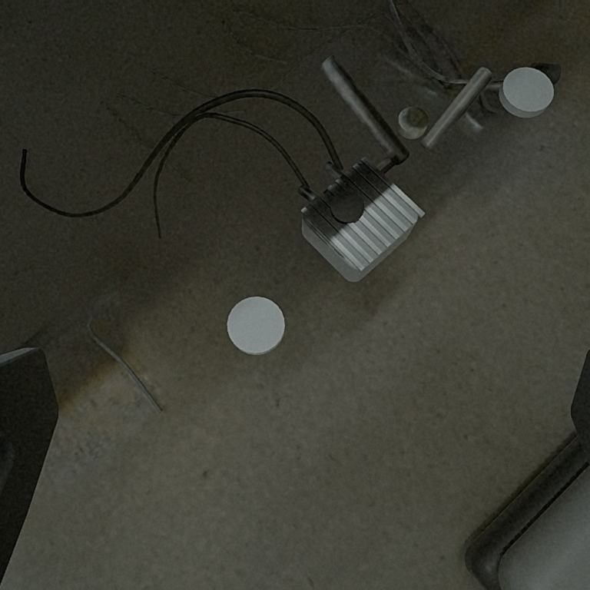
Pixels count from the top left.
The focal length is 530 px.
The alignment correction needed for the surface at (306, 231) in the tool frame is 0.8 centimeters to the right and 13.3 centimeters down.
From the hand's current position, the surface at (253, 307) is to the left.
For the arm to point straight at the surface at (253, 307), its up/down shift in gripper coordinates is 19.7 centimeters down.
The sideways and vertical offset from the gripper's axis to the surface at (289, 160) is 0.9 centimeters to the left and 6.3 centimeters down.
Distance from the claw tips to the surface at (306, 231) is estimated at 44.4 centimeters.
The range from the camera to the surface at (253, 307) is 52.0 centimeters.
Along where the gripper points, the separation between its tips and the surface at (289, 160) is 42.5 centimeters.
